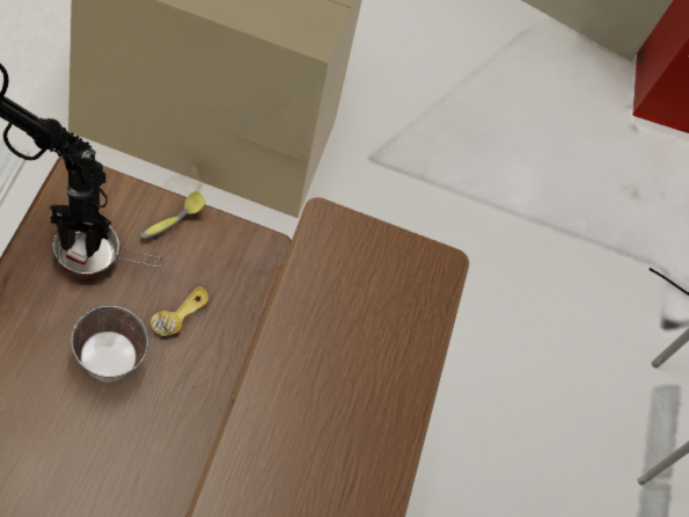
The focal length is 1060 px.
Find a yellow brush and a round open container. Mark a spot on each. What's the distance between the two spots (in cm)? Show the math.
Yellow brush: pixel (159, 321), depth ~ 159.9 cm
Round open container: pixel (112, 347), depth ~ 157.1 cm
Offset in the image plane ~ 7.5 cm
Depth offset = 159.9 - 157.1 = 2.8 cm
Distance = sqrt(offset in the image plane**2 + depth offset**2) = sqrt(7.5**2 + 2.8**2) = 8.0 cm
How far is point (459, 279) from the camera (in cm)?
157.5
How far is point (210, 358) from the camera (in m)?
1.59
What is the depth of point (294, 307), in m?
1.51
